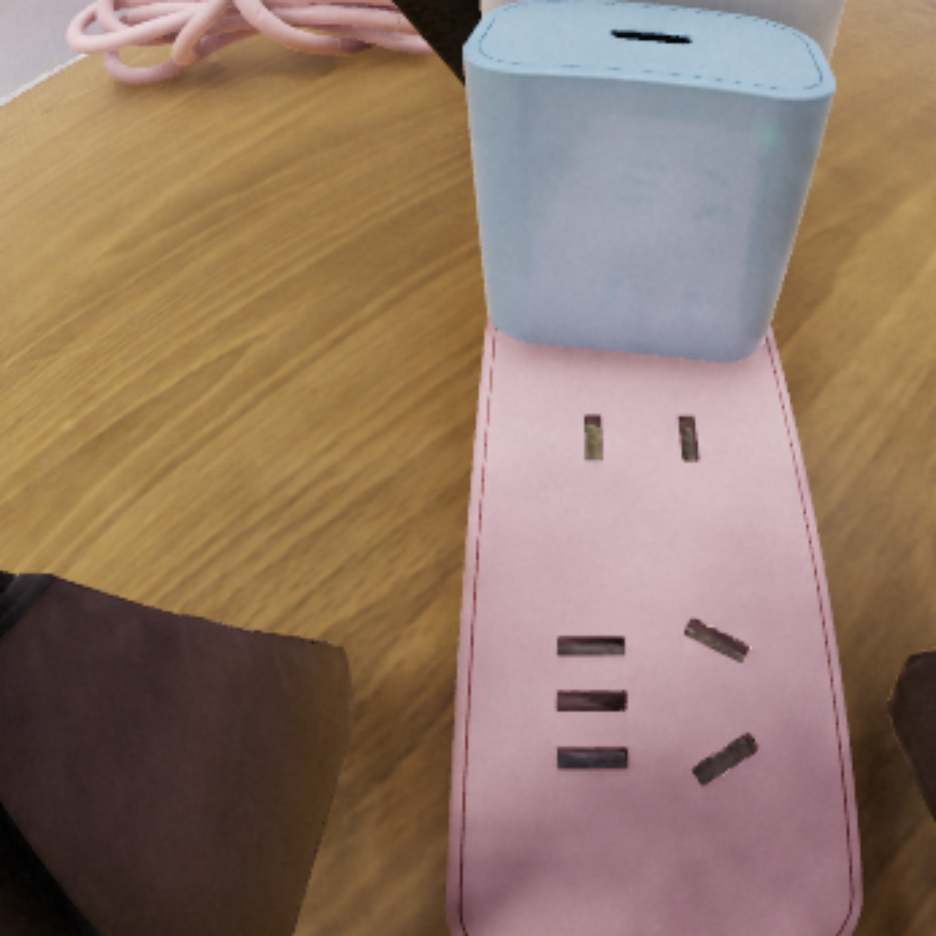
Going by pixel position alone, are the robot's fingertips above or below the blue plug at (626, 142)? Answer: below
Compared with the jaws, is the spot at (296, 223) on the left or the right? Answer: left
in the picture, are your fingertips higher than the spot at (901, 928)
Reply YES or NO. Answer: YES
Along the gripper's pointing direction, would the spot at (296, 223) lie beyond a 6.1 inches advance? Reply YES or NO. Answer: NO
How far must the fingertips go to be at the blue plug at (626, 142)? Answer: ~0.060 metres
